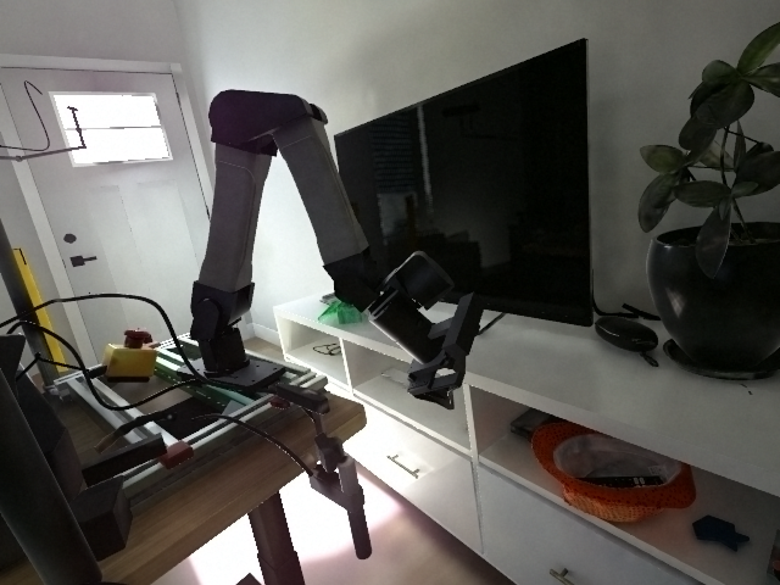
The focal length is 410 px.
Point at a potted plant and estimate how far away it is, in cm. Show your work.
Location: (701, 290)
Edges: (708, 63), (708, 366)
Size in pixels = 366 - 63 = 303 px
Physical size ≈ 48.2 cm
Distance from the camera = focal length · physical size / size in pixels = 410 · 48.2 / 303 = 65.2 cm
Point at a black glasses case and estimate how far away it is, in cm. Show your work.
Location: (618, 329)
Edges: (598, 319), (654, 348)
Size in pixels = √((654 - 598)² + (348 - 319)²) = 63 px
Physical size ≈ 13.5 cm
Distance from the camera = focal length · physical size / size in pixels = 410 · 13.5 / 63 = 87.9 cm
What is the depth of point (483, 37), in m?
1.20
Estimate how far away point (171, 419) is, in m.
0.56
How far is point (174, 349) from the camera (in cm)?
86.0
